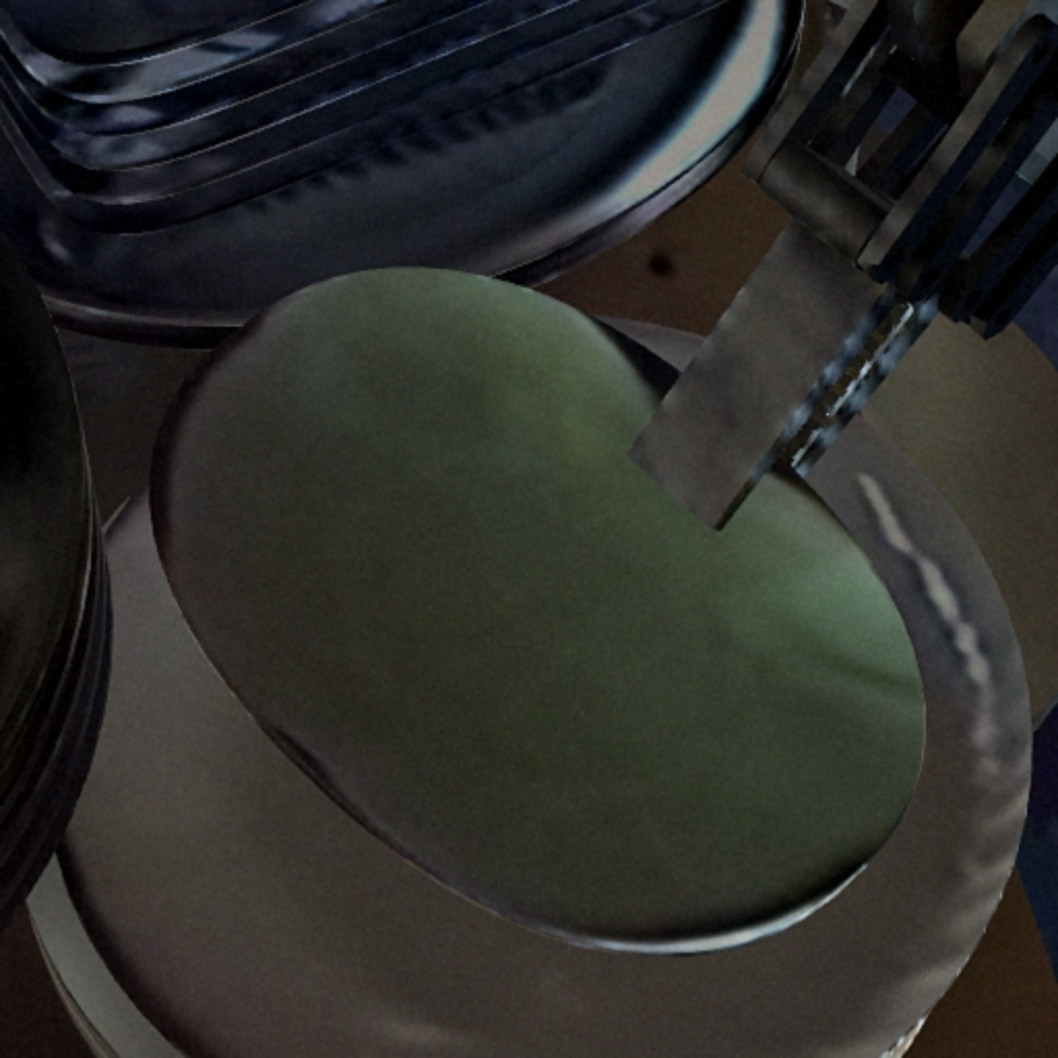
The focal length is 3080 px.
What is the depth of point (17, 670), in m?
0.540
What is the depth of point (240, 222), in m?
0.694
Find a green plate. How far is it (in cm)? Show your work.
Pixel: (465, 567)
Edge pixels: (218, 345), (853, 878)
Apparent size = √((853 - 218)² + (878 - 345)²) = 829 px
Actual size ≈ 16.1 cm
Distance from the camera = focal length · actual size / apparent size = 3080 · 16.1 / 829 = 59.8 cm
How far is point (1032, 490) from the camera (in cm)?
153.7
